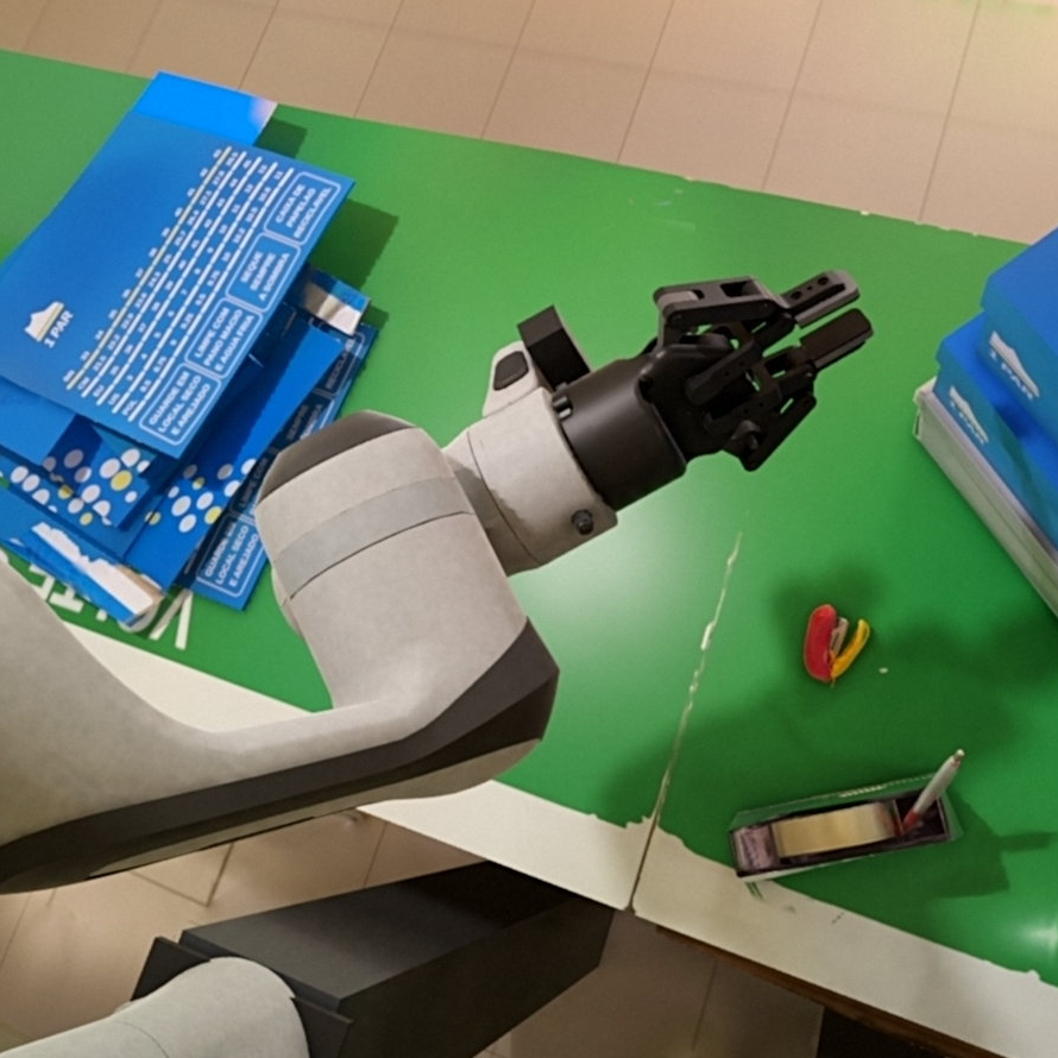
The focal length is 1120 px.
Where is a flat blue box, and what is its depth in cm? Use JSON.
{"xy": [95, 331], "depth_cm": 106.4}
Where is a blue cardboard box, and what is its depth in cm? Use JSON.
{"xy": [199, 474], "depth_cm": 105.9}
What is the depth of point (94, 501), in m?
1.06
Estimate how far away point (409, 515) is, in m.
0.50
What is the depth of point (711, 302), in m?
0.57
